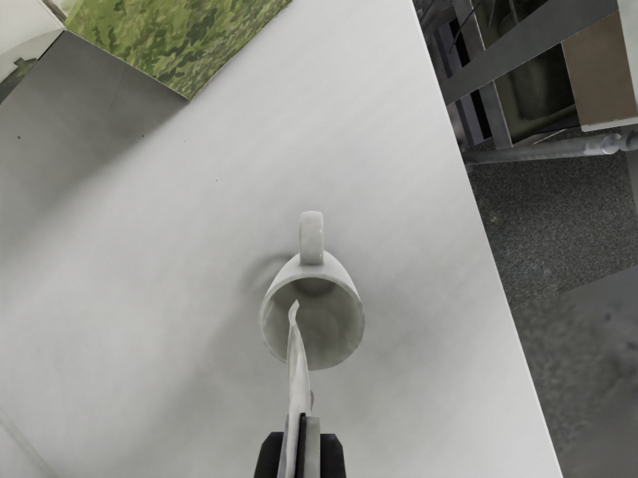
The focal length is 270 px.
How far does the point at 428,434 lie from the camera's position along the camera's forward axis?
320 mm

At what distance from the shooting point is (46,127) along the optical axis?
0.25 m

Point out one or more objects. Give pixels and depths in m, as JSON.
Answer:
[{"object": "long slender strip", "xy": [298, 388], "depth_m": 0.091}]

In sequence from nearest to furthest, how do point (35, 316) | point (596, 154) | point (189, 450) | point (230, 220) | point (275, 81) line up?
point (275, 81) < point (230, 220) < point (35, 316) < point (189, 450) < point (596, 154)

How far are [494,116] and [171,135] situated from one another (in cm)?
102.6

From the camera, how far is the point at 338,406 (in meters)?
0.31

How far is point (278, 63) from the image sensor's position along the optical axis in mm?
235

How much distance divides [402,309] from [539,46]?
0.62 metres

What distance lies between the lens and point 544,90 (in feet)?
2.59

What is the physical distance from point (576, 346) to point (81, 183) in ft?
6.21

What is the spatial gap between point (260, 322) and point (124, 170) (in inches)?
8.03

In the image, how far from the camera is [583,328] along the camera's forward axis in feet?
4.21

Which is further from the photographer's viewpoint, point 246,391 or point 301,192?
point 246,391

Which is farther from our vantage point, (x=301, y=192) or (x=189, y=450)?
(x=189, y=450)

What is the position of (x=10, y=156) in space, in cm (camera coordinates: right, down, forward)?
(-28.8, -7.7, 25.1)

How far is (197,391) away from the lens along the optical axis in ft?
1.01

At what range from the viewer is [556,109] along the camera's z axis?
80.2 centimetres

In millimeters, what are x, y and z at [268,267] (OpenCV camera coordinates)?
(-52, 29, 275)
